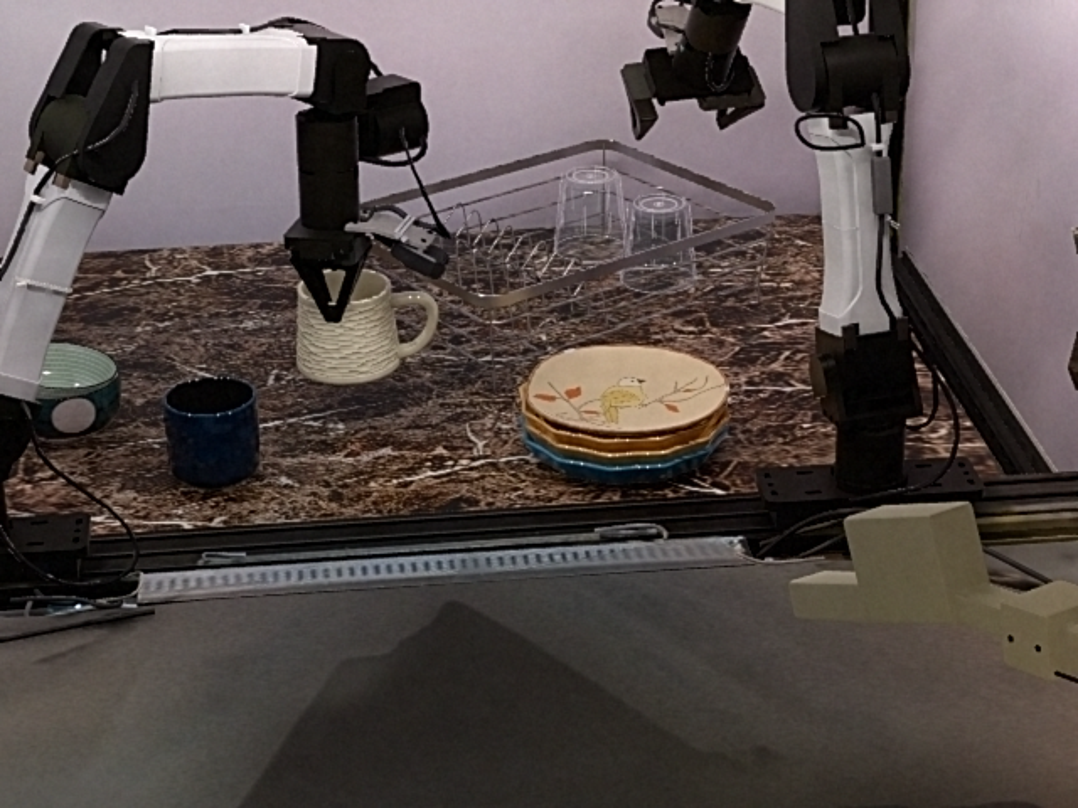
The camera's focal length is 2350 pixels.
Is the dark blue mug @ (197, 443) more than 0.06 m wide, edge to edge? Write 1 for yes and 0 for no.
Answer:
1
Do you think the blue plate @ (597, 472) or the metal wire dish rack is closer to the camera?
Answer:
the blue plate
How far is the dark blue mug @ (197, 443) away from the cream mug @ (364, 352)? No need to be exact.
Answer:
roughly 0.2 m
